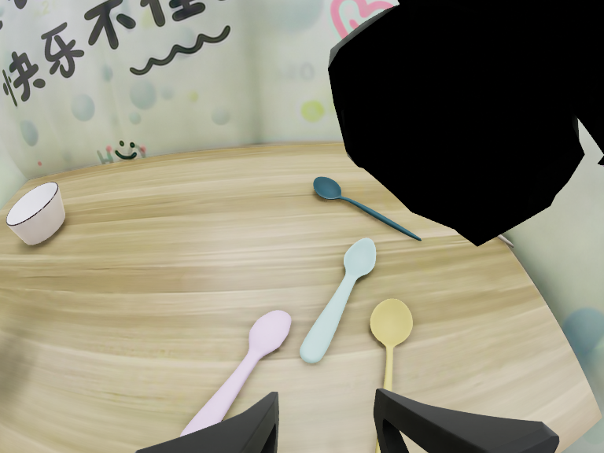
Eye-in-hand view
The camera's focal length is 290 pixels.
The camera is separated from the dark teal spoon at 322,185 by 0.424 m.
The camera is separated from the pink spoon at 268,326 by 0.244 m.
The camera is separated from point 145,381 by 0.205 m.
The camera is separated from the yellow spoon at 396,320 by 0.253 m.
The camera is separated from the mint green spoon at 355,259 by 0.318 m.
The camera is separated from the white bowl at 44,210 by 0.311 m.
